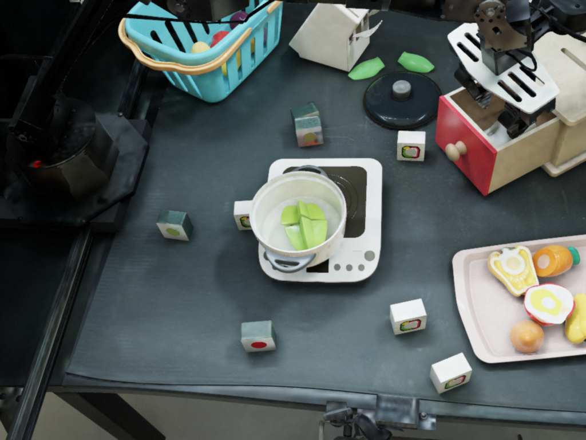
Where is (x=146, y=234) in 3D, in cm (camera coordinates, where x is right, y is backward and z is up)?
(-20.3, -86.8, -1.9)

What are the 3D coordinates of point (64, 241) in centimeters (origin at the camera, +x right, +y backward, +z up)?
(-32.1, -88.0, -3.0)

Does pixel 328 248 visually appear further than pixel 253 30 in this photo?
No

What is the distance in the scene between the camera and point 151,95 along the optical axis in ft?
3.349

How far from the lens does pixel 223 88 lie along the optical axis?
37.85 inches

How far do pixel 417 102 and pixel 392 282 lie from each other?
292 millimetres

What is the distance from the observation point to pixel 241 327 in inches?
28.73

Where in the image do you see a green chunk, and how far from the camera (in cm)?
[301, 231], 75.2 cm

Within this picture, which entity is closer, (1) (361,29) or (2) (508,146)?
(2) (508,146)

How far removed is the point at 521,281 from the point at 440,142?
227mm

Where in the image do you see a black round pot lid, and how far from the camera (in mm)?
[409,103], 919 mm

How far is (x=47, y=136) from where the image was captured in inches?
31.43

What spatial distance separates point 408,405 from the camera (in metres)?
0.644

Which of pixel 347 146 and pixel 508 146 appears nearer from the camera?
pixel 508 146

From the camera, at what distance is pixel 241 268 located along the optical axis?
2.683 ft

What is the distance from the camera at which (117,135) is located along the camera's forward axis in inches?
36.30

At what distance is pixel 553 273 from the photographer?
2.394 ft

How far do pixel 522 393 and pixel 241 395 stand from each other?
0.314m

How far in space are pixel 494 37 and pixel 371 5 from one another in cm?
13.1
